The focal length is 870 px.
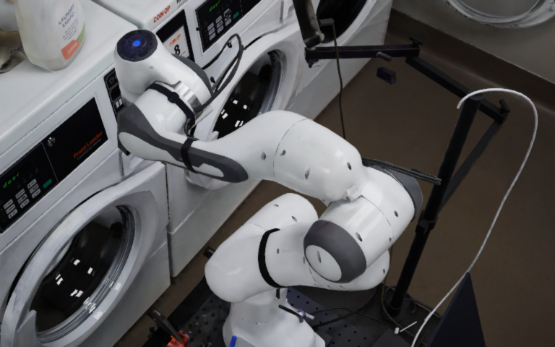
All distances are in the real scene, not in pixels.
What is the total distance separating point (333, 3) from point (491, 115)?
1.45 metres

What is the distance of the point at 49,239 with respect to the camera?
199.5 centimetres

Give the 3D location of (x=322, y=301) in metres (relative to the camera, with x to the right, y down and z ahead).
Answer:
(0.104, 0.293, 1.996)

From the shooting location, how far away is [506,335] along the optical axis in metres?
2.82

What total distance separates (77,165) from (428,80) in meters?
1.92

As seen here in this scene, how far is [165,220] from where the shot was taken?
244.2 centimetres

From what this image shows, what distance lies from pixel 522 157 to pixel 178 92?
2.16m

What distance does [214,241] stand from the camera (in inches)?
117.21

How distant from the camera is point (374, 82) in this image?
11.468 feet

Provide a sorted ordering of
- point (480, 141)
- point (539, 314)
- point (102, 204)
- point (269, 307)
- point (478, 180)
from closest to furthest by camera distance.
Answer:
point (269, 307), point (480, 141), point (102, 204), point (539, 314), point (478, 180)

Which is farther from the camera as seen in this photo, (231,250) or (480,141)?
(480,141)

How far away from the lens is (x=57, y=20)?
1.77m

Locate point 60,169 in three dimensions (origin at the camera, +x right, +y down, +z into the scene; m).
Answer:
(-0.481, -0.009, 1.926)

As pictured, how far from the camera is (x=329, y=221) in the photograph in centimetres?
127.4

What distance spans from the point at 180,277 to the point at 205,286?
35.35 inches

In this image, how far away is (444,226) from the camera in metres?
3.08

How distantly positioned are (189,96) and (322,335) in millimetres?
688

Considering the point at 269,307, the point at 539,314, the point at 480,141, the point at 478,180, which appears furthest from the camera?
the point at 478,180

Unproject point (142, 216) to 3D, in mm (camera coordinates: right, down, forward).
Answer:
(-356, 114, 2297)

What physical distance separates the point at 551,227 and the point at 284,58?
1197 mm

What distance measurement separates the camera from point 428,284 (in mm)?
2923

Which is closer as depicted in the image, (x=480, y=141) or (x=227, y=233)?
(x=480, y=141)

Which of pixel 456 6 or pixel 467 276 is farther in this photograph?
pixel 456 6
